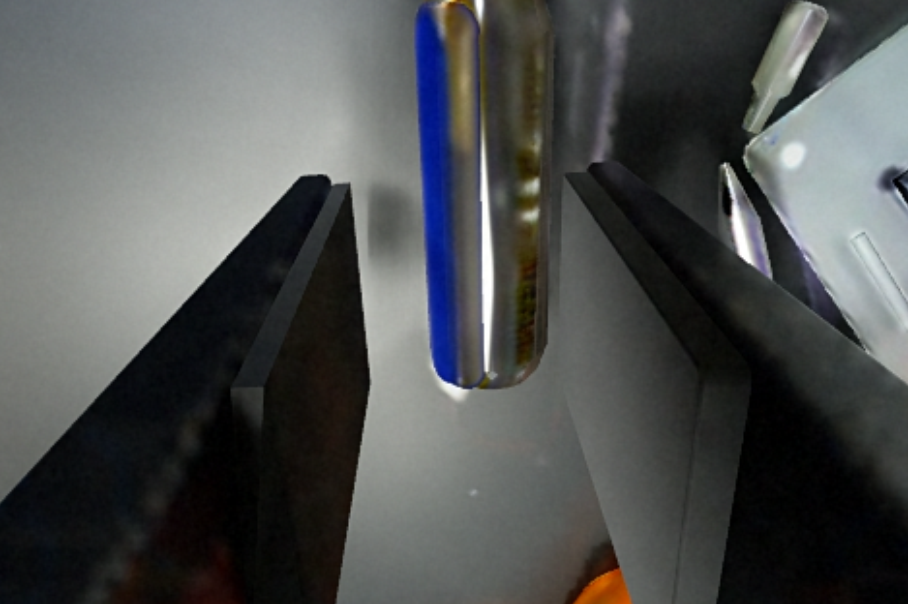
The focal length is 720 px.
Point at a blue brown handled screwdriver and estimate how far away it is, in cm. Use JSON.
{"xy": [471, 211], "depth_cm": 9.6}
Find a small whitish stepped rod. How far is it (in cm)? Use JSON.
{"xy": [781, 76], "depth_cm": 10.1}
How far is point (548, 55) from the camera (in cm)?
9.2
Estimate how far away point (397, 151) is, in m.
0.11
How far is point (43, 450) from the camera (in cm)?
13.4
